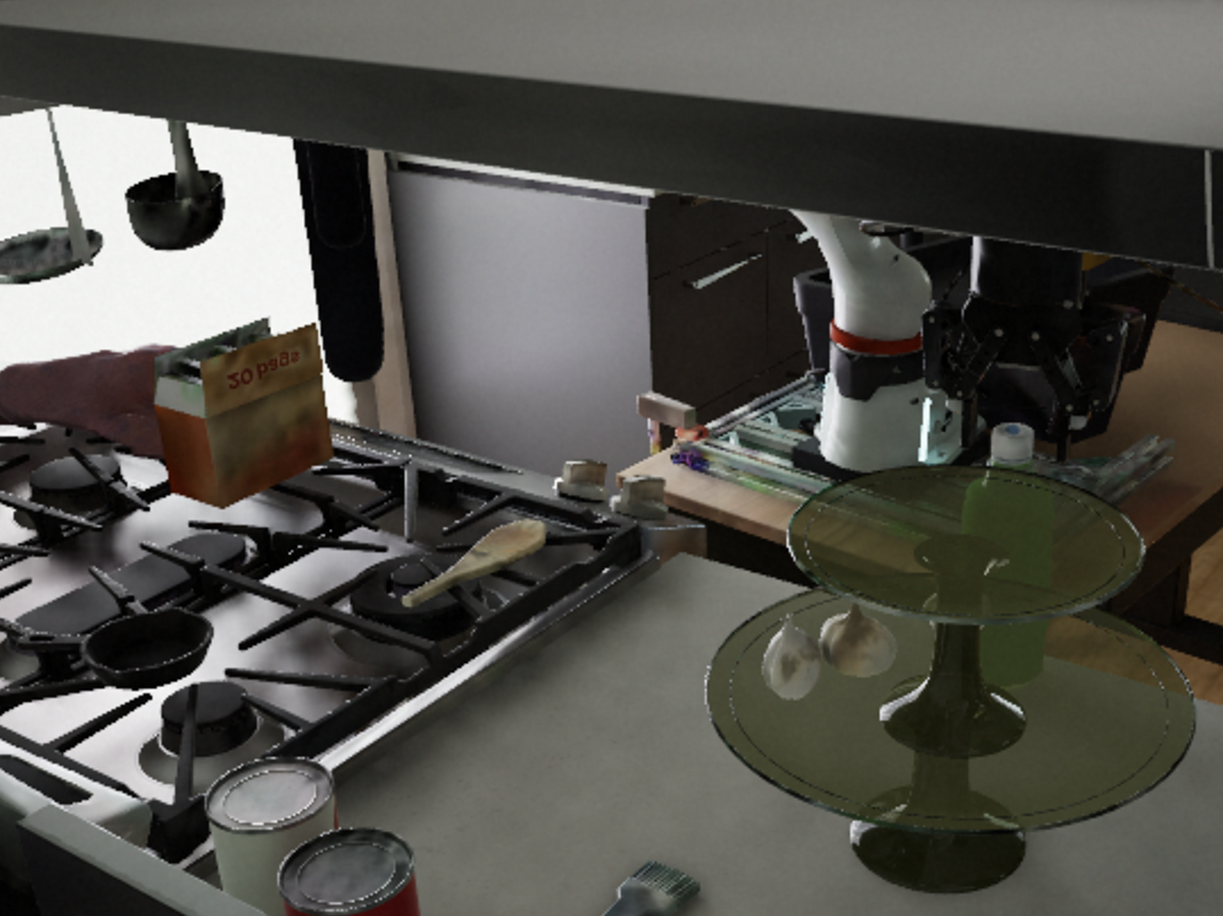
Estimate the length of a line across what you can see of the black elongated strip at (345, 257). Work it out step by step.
True span ≈ 4.0 cm
Endpoints: (311, 262), (376, 253)
Span in pixels = √((376 - 311)² + (262 - 253)²) = 66 px
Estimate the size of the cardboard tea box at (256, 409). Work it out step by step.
True span ≈ 15.4 cm
Endpoints: (159, 428), (324, 397)
Span in pixels = √((324 - 159)² + (428 - 397)²) = 168 px
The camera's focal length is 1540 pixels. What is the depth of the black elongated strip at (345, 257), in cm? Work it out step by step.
Distance from the camera = focal length · true span / span in pixels = 1540 · 4.0 / 66 = 93.3 cm
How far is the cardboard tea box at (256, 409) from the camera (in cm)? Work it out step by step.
Distance from the camera = focal length · true span / span in pixels = 1540 · 15.4 / 168 = 141.2 cm
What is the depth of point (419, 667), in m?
1.294
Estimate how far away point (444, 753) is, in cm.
112.7
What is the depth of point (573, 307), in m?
2.875
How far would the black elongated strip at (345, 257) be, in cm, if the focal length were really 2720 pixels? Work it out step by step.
Distance from the camera = focal length · true span / span in pixels = 2720 · 4.0 / 66 = 164.8 cm
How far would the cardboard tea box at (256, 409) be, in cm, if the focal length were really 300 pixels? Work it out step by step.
Distance from the camera = focal length · true span / span in pixels = 300 · 15.4 / 168 = 27.5 cm
